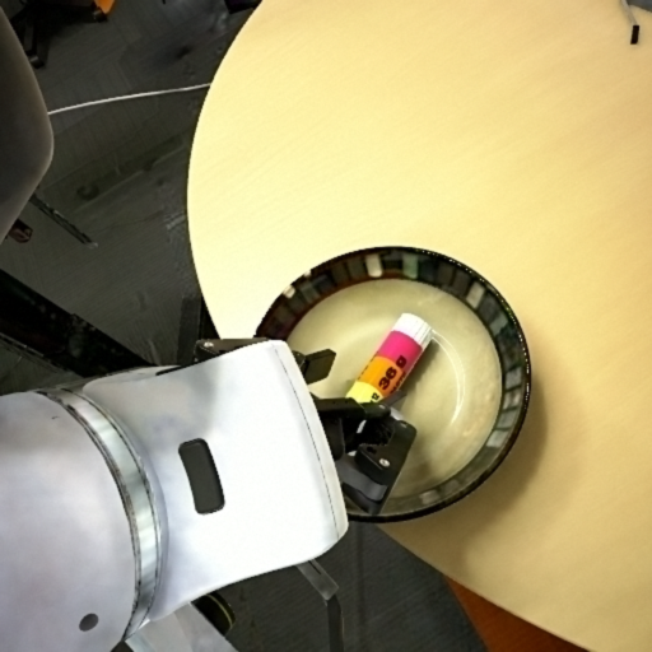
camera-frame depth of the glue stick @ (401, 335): 0.37 m
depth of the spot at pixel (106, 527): 0.13 m
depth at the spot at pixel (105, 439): 0.14 m
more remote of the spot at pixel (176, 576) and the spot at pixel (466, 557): the spot at pixel (466, 557)
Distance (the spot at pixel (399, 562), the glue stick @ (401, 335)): 0.79 m
